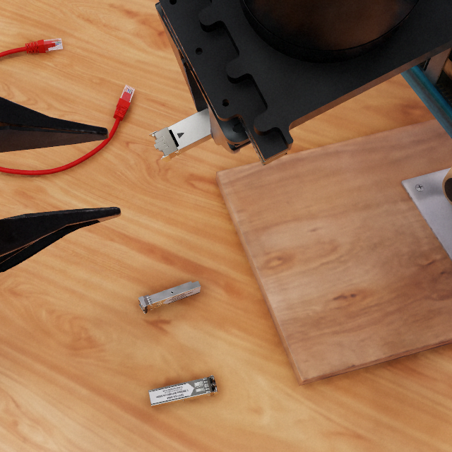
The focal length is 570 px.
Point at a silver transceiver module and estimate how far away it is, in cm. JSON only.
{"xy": [191, 138], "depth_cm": 27.9}
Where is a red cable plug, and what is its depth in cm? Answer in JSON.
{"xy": [128, 91], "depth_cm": 64.6}
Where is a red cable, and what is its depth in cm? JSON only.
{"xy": [109, 138], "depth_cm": 61.9}
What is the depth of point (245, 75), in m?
0.185
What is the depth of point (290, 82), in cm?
18.1
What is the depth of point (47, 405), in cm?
47.2
